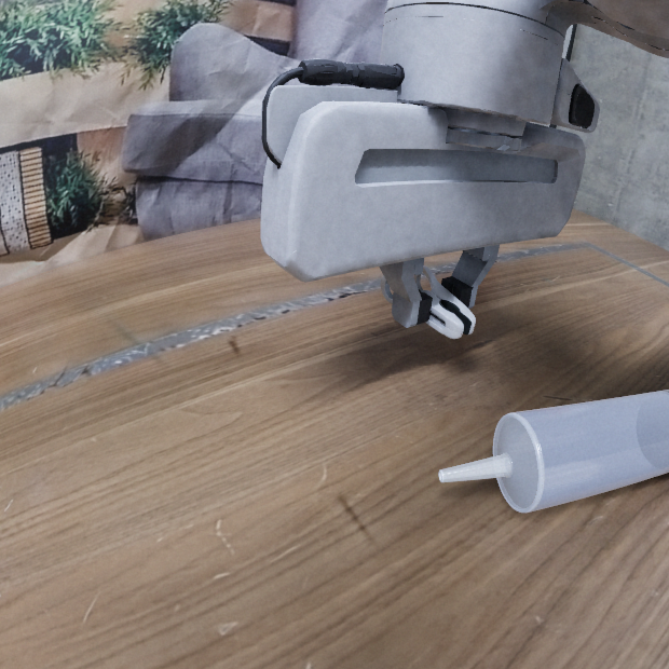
the white clothespin at (458, 316) depth (from camera) (m): 0.229
nearest to cam (the point at (547, 100)|the point at (360, 42)): point at (547, 100)
the clear syringe at (560, 458) depth estimate (m): 0.149
